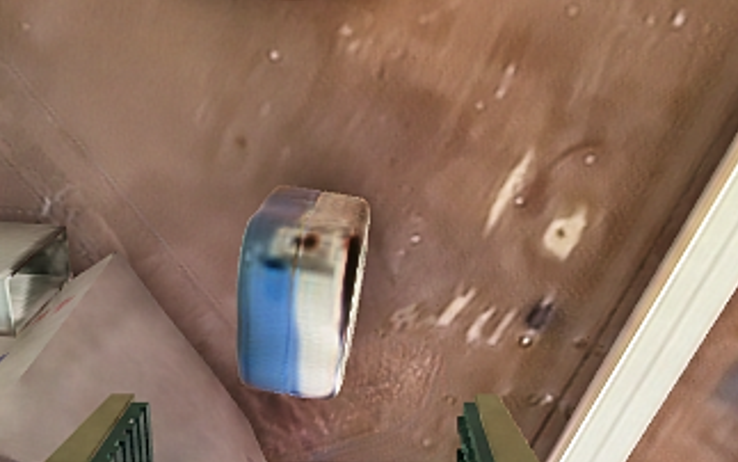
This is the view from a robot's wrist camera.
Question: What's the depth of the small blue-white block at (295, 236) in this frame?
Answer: approximately 19.3 centimetres

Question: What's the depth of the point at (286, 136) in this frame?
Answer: approximately 24.3 centimetres

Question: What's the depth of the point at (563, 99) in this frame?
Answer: approximately 23.4 centimetres

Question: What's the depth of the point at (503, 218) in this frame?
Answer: approximately 24.8 centimetres

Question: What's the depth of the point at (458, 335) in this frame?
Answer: approximately 26.3 centimetres

